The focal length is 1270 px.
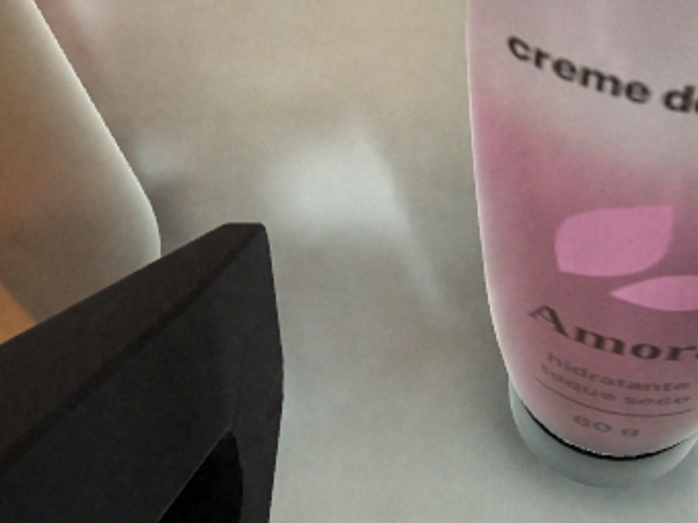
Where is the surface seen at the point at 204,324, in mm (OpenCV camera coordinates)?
(-8, 3, 70)

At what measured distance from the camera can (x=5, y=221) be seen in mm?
170

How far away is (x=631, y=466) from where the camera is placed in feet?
0.63

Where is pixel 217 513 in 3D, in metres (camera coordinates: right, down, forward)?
(-0.008, 0.015, 0.078)

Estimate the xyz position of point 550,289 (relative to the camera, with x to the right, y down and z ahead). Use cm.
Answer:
(2.4, 0.3, 14.7)

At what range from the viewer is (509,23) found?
0.369ft

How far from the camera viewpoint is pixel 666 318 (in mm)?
143

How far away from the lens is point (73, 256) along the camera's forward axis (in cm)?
19.0

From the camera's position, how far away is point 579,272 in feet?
0.46

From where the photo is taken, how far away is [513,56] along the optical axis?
0.12m

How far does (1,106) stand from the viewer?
0.16m

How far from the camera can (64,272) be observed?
0.622 feet
